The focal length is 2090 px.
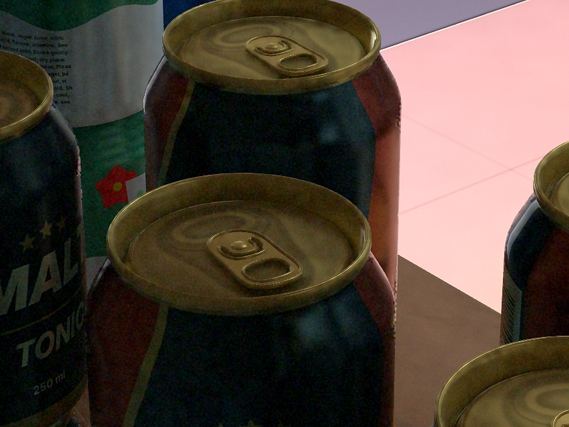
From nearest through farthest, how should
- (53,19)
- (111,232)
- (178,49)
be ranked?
(111,232) < (178,49) < (53,19)

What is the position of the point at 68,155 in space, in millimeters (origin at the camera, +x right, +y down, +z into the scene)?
(-51, -14, 490)

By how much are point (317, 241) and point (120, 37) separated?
24.9cm

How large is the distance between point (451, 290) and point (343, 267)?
340mm

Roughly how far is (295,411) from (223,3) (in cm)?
15.7

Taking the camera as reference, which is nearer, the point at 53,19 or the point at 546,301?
the point at 546,301

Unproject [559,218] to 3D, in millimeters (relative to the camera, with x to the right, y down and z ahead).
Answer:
(57, 1, 435)

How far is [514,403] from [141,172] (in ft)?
1.087

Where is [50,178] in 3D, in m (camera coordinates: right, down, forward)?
(-0.054, -0.008, 0.481)

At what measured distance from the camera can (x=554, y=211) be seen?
1.429 ft

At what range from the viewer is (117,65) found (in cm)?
67.0

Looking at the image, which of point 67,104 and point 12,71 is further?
point 67,104

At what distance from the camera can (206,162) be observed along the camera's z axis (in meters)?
0.501

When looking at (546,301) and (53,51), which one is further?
(53,51)

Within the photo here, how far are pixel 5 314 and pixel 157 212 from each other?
6.0cm

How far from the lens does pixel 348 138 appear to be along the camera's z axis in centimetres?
50.1

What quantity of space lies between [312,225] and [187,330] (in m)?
0.044

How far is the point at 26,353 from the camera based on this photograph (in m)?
0.493

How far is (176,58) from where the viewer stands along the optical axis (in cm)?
50.5

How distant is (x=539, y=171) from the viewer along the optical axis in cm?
45.1

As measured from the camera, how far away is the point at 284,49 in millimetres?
516

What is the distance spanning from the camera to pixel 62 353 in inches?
19.79

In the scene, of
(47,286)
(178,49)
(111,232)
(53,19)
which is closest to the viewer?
(111,232)
